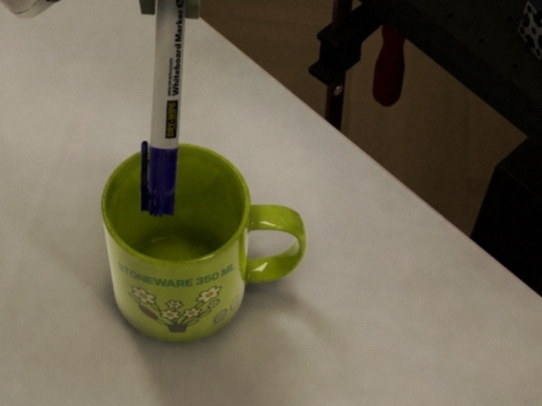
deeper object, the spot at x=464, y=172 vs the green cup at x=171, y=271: The spot at x=464, y=172
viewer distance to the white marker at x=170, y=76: 57.9 cm
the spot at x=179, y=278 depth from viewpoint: 64.1 cm
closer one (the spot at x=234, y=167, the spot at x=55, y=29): The spot at x=234, y=167
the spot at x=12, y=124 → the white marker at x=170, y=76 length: 25.5 cm
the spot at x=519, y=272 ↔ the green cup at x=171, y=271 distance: 70.6 cm
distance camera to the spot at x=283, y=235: 75.6 cm
